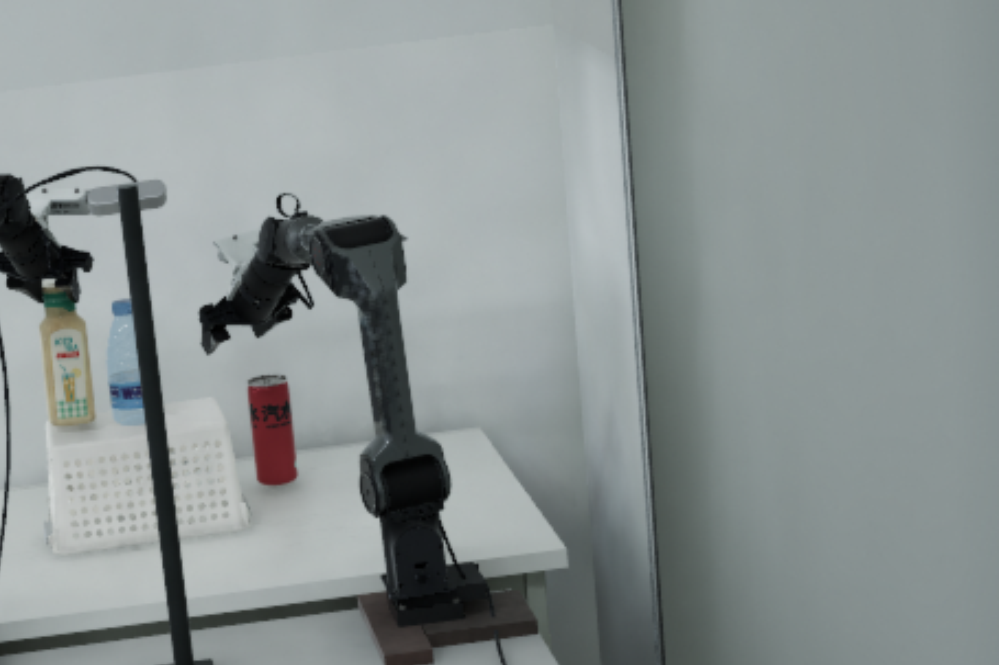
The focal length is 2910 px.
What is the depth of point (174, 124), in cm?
399.4
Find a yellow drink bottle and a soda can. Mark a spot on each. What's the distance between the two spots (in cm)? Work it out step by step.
Yellow drink bottle: at (62, 354), depth ≈ 377.3 cm
Soda can: at (271, 470), depth ≈ 396.7 cm
Offset in the image plane ≈ 31.1 cm
Depth offset = 396.7 - 377.3 = 19.4 cm
Total distance = √(offset in the image plane² + depth offset²) = √(31.1² + 19.4²) = 36.7 cm
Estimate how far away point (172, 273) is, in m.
4.054
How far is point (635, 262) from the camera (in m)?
3.663
